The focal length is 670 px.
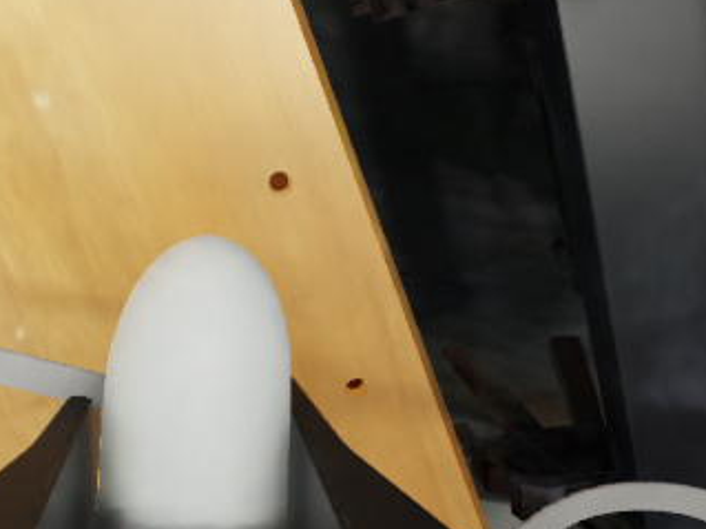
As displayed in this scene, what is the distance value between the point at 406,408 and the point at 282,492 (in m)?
0.145

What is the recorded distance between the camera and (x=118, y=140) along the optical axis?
0.701ft

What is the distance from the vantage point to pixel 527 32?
0.880 m

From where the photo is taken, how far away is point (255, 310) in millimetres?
107

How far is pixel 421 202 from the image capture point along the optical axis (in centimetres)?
100.4

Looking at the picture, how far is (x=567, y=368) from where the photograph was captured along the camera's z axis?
0.417 metres

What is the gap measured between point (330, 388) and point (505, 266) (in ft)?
2.719

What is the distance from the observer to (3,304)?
0.219 meters

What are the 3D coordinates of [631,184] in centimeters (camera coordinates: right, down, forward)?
(8.4, -2.4, 24.8)

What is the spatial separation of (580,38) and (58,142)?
165 millimetres

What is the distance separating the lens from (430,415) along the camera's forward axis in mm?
258

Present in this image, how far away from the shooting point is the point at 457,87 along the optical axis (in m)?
0.973

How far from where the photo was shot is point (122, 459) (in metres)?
0.103

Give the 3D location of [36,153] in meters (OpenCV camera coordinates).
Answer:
(-0.106, -0.037, 0.210)

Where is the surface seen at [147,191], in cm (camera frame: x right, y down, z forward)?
(-7.0, -2.5, 21.9)
